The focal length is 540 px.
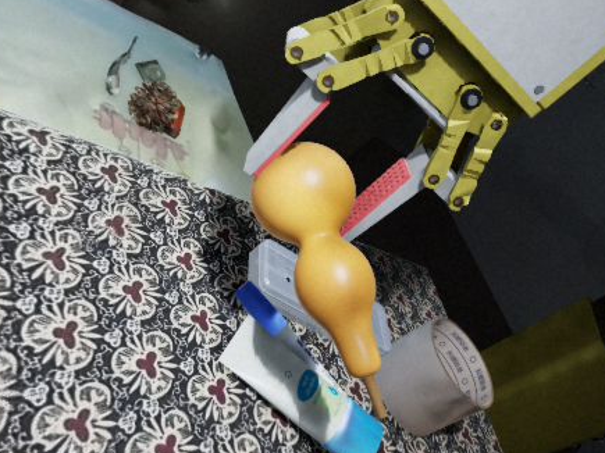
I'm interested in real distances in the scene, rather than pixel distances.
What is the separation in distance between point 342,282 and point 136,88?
457 mm

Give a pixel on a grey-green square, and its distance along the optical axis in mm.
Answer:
[152, 70], 712 mm

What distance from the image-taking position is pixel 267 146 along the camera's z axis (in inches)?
10.82

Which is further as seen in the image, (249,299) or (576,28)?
(249,299)

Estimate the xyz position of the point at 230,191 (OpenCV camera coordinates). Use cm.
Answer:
(-9.2, -4.5, 68.8)

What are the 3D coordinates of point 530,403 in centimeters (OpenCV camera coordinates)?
(34.5, 26.8, 83.7)

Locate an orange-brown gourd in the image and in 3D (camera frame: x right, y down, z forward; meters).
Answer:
(316, 199), at (0.007, -0.014, 0.274)

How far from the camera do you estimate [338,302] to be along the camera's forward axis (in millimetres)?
268

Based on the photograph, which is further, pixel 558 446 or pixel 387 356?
pixel 558 446

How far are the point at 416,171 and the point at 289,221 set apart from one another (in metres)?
0.071

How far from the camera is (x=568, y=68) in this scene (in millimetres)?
245

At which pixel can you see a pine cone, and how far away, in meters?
[153,114], 0.620 meters

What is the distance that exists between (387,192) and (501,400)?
0.681 metres

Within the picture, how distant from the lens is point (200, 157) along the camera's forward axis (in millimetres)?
684

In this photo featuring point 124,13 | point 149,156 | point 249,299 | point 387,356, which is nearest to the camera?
point 249,299

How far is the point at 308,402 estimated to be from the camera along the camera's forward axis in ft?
1.160

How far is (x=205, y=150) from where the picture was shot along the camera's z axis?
700 mm

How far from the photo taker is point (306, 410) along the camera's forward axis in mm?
351

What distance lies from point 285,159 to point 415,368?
23.3 cm

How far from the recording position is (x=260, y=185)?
283mm
